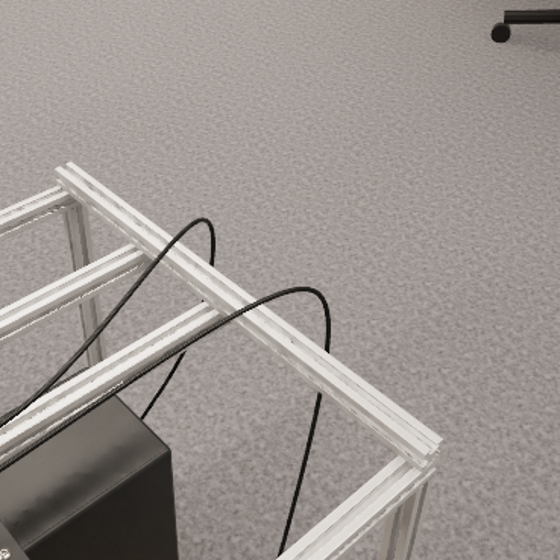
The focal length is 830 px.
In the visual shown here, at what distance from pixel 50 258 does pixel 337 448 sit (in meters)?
0.701

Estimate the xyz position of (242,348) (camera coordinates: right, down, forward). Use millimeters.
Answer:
(-69, 119, 1469)

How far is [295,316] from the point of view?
153.6 cm

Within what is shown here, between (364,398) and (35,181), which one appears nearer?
(364,398)

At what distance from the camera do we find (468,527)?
122.3cm

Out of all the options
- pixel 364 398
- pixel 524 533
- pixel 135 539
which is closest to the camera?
pixel 364 398

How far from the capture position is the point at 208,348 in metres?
1.466

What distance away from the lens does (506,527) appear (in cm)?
122.6

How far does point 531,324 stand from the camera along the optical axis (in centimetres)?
154.6

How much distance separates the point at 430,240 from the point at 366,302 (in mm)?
244

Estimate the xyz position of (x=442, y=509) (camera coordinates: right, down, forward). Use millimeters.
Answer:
(234, 331, 1243)

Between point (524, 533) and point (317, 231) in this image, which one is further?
point (317, 231)

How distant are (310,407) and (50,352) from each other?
462mm

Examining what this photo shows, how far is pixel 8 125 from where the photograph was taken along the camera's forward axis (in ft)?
6.613

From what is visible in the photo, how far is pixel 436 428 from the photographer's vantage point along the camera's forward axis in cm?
135.4

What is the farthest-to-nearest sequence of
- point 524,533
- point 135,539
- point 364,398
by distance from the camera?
point 524,533, point 135,539, point 364,398

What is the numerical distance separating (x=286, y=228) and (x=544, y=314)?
53.1 centimetres

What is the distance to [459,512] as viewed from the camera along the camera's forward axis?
124.1 centimetres

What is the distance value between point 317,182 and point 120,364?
1269 mm

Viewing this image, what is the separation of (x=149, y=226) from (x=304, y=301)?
0.847 metres

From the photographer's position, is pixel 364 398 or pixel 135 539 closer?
pixel 364 398

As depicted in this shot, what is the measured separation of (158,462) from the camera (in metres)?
0.863

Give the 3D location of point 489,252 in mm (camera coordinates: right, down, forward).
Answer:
(420, -57, 1699)
